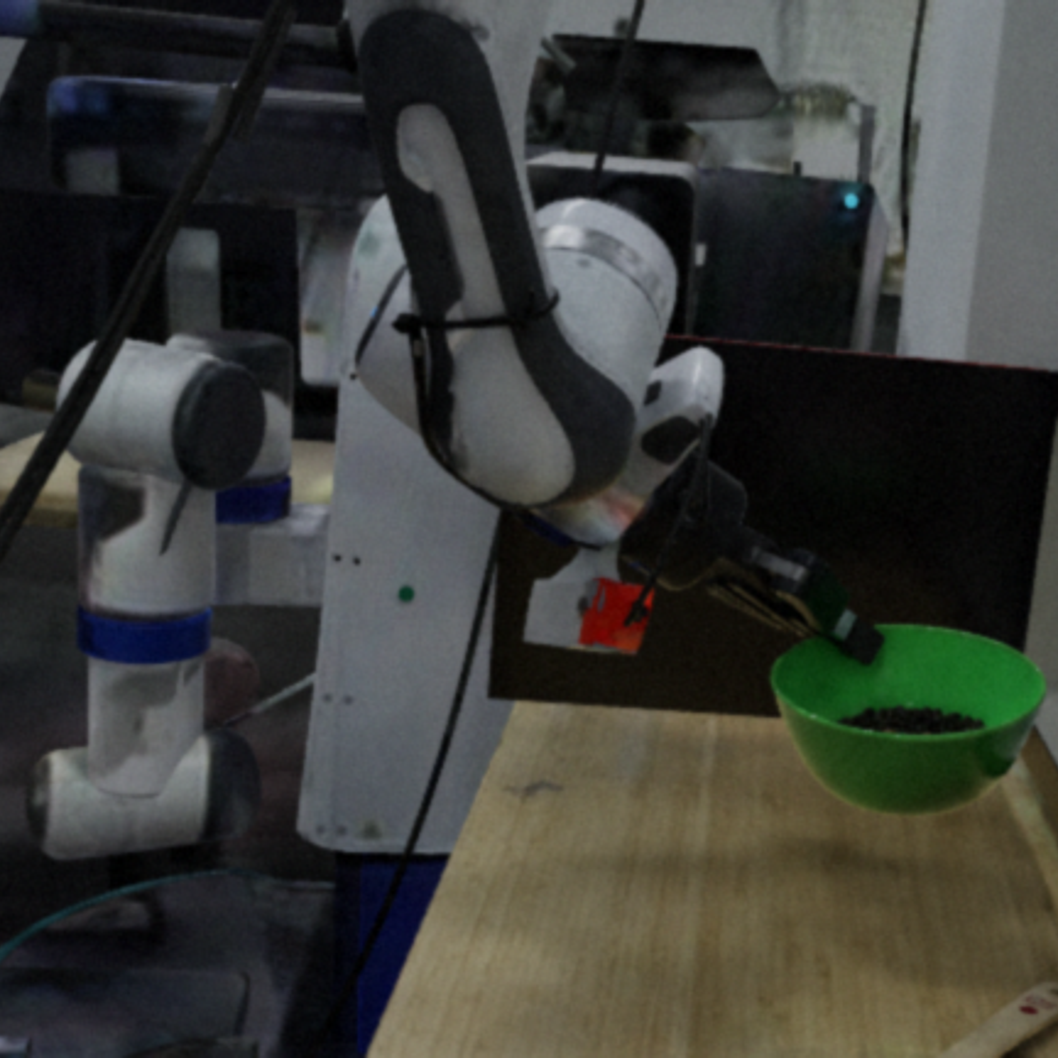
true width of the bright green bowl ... 14.0 cm
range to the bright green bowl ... 113.6 cm
